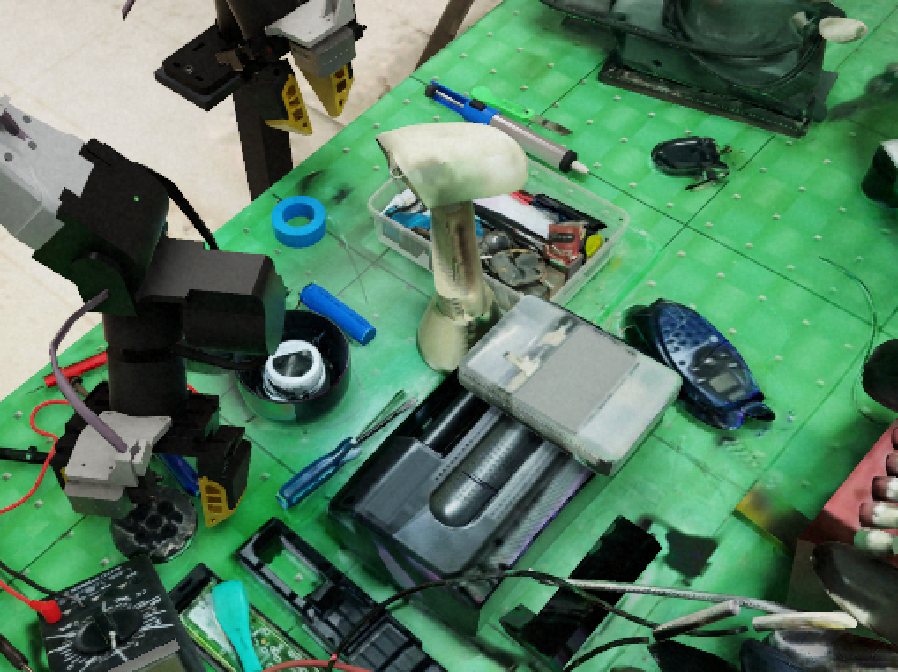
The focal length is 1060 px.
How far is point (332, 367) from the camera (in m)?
0.908
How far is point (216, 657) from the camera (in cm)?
77.2
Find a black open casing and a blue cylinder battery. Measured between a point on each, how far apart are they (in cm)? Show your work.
Black open casing: pixel (343, 604), depth: about 78.6 cm
Blue cylinder battery: pixel (346, 314), depth: about 92.2 cm
Gap across the image: about 22.9 cm
Depth gap = 92.2 - 78.6 = 13.6 cm
Total distance = sqrt(gap across the image^2 + depth gap^2) = sqrt(22.9^2 + 13.6^2) = 26.6 cm
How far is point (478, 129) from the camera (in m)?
0.730
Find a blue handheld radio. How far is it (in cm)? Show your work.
Location: (733, 394)
Edges: (648, 305), (744, 420)
Size in the image = sqrt((744 - 648)^2 + (420 - 305)^2) = 150 px
Physical size: about 12.4 cm
Distance from the camera = focal length * physical size / size in the image = 1060 * 12.4 / 150 = 87.6 cm
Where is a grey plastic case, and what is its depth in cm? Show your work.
Location: (554, 388)
Edges: (490, 328), (648, 431)
Size in the image = sqrt((648 - 490)^2 + (431 - 328)^2) = 189 px
Physical size: about 14.0 cm
Distance from the camera = focal length * physical size / size in the image = 1060 * 14.0 / 189 = 78.5 cm
